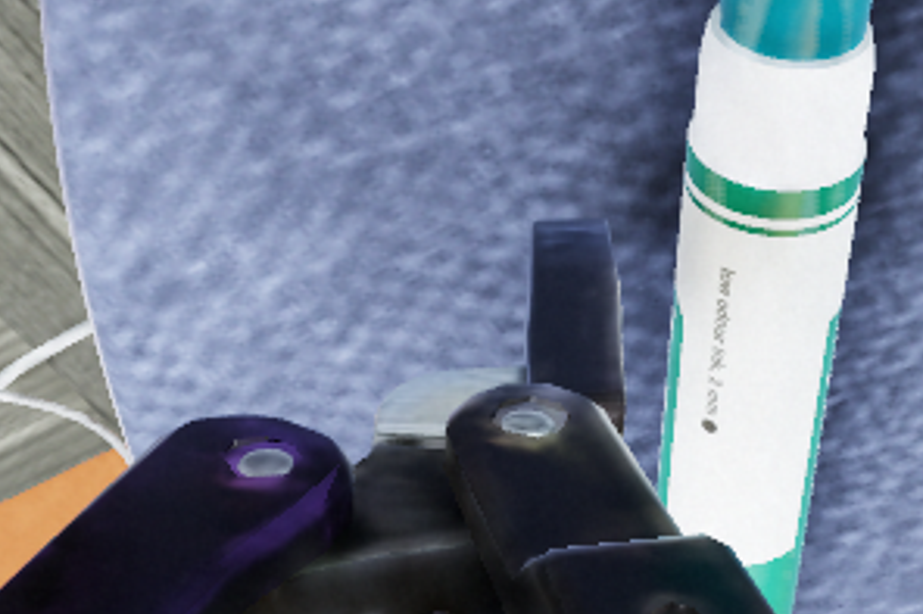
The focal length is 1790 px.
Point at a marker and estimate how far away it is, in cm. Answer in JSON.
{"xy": [778, 197], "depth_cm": 16.9}
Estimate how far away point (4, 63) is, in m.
1.043
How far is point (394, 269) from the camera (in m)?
0.195
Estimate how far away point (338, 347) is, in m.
0.202
